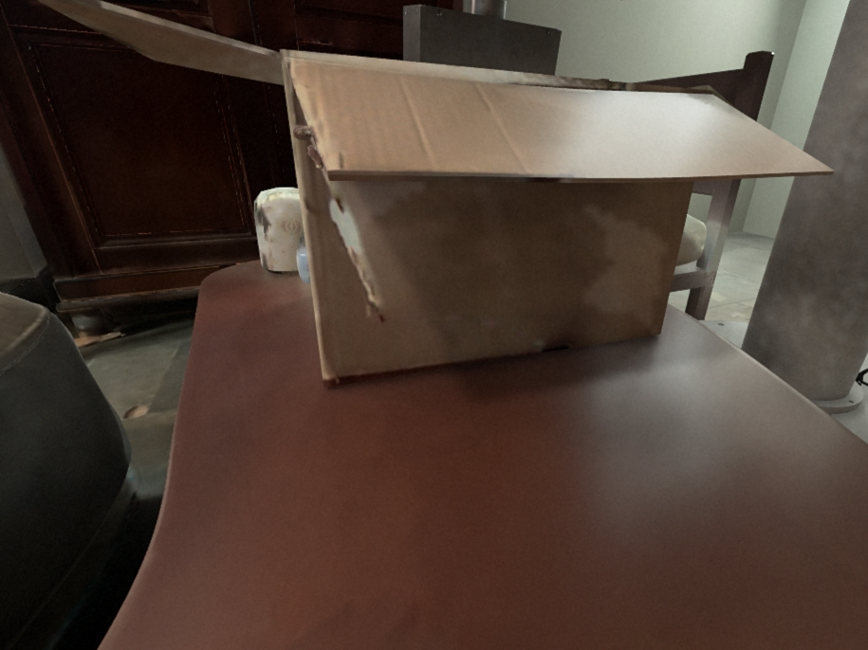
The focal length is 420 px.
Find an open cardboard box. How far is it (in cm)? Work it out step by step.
Location: (461, 207)
Edges: (368, 380), (418, 62)
Size in the image = √((418 − 368)² + (380 − 62)²) = 322 px
True size ≈ 30.7 cm
Distance = focal length × true size ÷ size in the image = 420 × 30.7 ÷ 322 = 40.0 cm
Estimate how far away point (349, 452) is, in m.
0.360
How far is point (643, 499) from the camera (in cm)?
32.0
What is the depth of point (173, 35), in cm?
33.1
